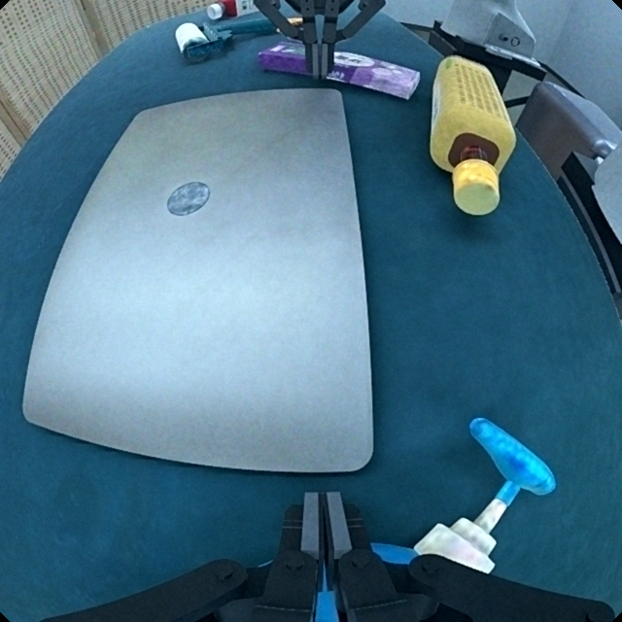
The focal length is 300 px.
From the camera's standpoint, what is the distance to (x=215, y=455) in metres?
0.12

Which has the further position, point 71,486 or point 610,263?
point 610,263

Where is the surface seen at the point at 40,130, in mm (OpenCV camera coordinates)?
(-449, -299, 282)

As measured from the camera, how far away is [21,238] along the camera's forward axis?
7.40 inches

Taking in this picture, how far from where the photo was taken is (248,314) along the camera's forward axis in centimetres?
14.1

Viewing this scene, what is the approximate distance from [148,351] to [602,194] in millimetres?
381

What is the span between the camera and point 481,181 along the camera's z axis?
14.0cm

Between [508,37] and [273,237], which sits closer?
[273,237]

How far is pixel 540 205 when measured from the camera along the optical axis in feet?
0.64

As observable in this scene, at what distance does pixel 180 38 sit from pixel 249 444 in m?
0.54

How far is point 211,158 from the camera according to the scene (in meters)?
0.19

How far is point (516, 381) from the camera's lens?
0.462ft

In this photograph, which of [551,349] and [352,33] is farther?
[352,33]

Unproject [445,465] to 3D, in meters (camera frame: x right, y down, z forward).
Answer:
(0.068, 0.078, 0.126)

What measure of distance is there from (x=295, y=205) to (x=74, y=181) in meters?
0.24

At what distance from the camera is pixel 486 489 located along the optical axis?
11.9 centimetres

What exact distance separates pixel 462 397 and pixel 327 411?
0.243 feet

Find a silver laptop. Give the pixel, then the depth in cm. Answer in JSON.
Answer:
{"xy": [221, 259], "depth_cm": 15.3}

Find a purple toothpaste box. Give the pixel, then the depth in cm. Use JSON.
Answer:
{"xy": [347, 72], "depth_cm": 24.1}
